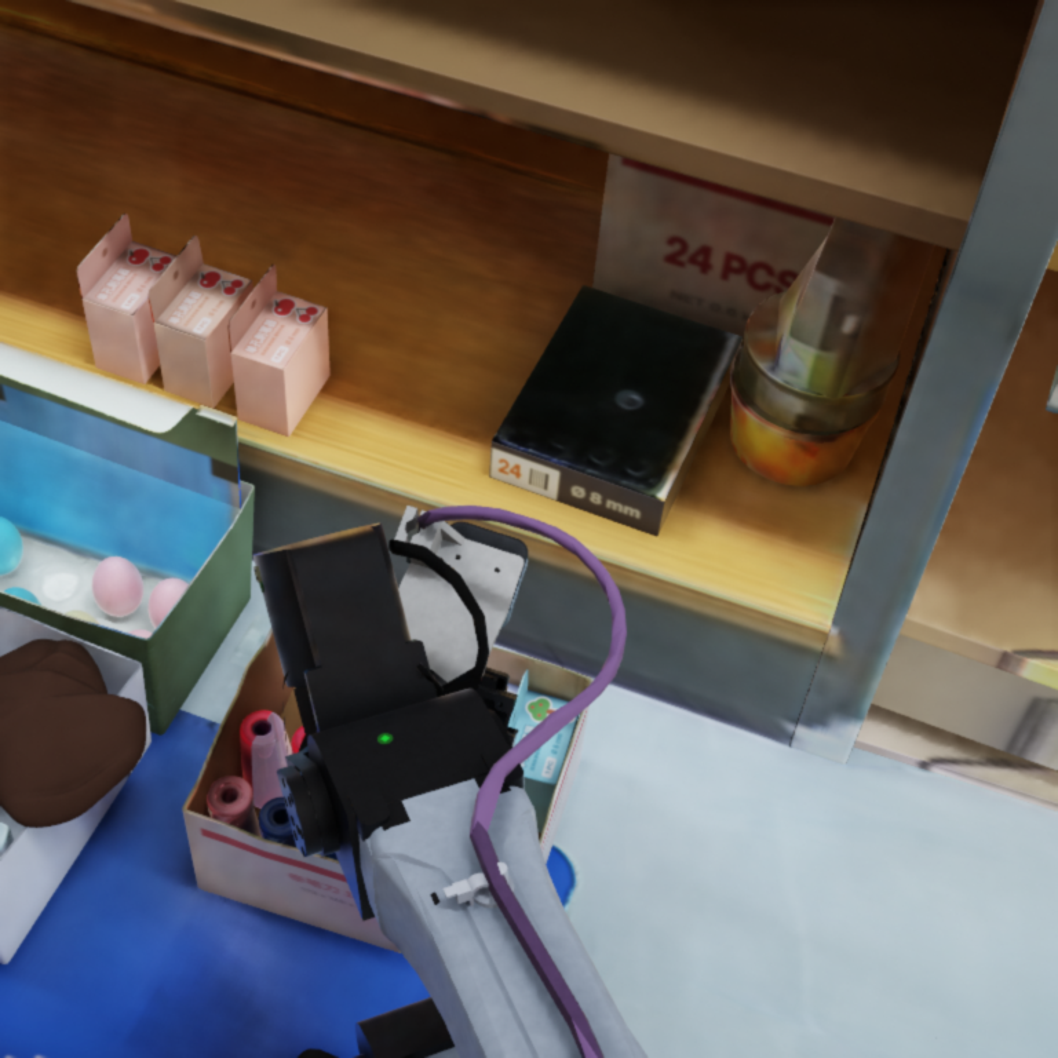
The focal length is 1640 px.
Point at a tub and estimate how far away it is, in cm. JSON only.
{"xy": [820, 411], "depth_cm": 90.2}
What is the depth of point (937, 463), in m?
0.780
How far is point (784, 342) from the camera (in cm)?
88.7
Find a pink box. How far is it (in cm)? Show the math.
Location: (265, 358)
Edge pixels: (236, 411), (310, 301)
Apparent size = √((310 - 236)² + (411 - 301)²) = 133 px
Physical size ≈ 7.7 cm
Depth = focal length · physical size / apparent size = 1640 · 7.7 / 133 = 94.9 cm
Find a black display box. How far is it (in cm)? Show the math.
Location: (620, 369)
Edge pixels: (529, 376), (703, 438)
Apparent size = √((703 - 529)² + (438 - 376)²) = 185 px
Physical size ≈ 10.8 cm
Depth = focal length · physical size / apparent size = 1640 · 10.8 / 185 = 95.7 cm
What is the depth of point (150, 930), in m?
0.894
